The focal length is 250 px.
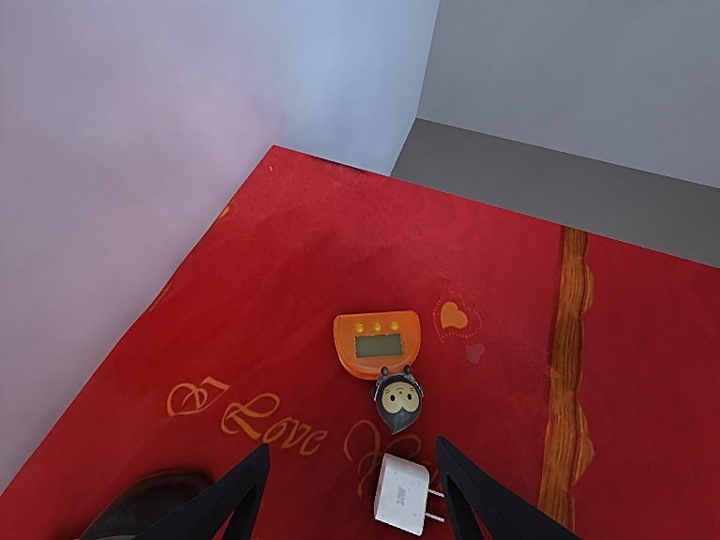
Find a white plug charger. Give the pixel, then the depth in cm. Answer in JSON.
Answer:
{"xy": [408, 484], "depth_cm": 16.5}

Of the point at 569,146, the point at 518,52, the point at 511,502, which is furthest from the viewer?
the point at 569,146

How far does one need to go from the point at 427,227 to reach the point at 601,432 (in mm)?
227

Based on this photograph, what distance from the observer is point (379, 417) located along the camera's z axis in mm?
200

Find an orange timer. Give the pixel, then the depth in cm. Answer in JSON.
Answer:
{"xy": [390, 352], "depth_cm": 18.5}

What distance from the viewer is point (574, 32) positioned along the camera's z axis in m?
0.992

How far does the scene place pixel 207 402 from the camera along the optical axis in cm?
20.5

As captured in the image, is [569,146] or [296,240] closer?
[296,240]

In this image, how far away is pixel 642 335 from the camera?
22.7 cm

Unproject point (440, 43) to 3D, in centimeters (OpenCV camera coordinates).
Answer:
(38.3, -108.1, 117.2)

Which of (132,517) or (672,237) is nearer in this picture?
(132,517)

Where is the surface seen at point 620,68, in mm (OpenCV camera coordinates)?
(1093, -844, 1032)

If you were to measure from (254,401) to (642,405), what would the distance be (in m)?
0.321

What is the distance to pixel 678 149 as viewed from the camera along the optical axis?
118.7 cm

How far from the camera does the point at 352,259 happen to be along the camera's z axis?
0.858 ft

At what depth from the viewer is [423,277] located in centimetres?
25.2

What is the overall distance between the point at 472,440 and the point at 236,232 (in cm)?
29.9

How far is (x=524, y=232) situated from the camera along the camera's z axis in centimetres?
27.5

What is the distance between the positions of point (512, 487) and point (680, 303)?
0.244 meters
